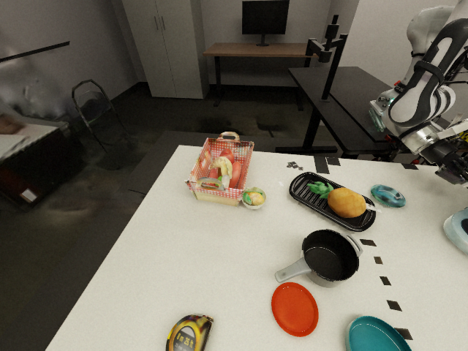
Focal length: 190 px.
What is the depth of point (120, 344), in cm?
38.2
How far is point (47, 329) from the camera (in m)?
1.010
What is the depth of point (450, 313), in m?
0.408
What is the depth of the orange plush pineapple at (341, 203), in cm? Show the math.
True size ≈ 8.4 cm
Edges: (337, 214), (348, 188)
Size in the image = √((348 − 337)² + (214 − 188)²) = 28 px
Depth = focal length × true size ÷ size in the image = 190 × 8.4 ÷ 28 = 57.0 cm
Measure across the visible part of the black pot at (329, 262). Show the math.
True size ≈ 12.3 cm
Edges: (316, 284), (322, 229)
Size in the image = √((322 − 316)² + (284 − 229)²) = 55 px
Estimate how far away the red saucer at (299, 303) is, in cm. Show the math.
True size ≈ 10.0 cm
Edges: (275, 319), (314, 299)
Size in the image = √((314 − 275)² + (319 − 299)²) = 44 px
Depth = focal length × true size ÷ size in the image = 190 × 10.0 ÷ 44 = 43.2 cm
